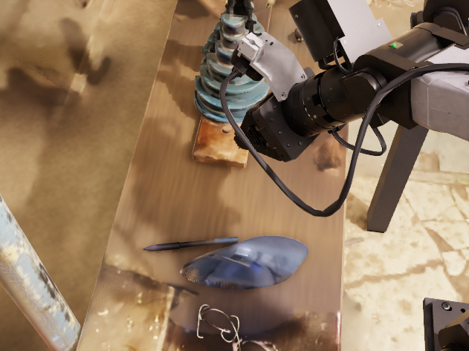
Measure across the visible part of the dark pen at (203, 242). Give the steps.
Actual span ~ 12.4 cm
Edges: (143, 248), (237, 239)
Apparent span = sqrt((237 - 143)**2 + (248 - 239)**2) = 94 px
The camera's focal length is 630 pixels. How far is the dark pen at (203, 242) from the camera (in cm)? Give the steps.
Depth = focal length * actual span / apparent span = 630 * 12.4 / 94 = 83.1 cm
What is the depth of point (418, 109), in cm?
49.6
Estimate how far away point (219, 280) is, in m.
0.79
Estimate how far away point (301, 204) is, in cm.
56.5
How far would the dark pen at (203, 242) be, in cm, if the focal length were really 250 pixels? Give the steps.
Depth = focal length * actual span / apparent span = 250 * 12.4 / 94 = 33.0 cm
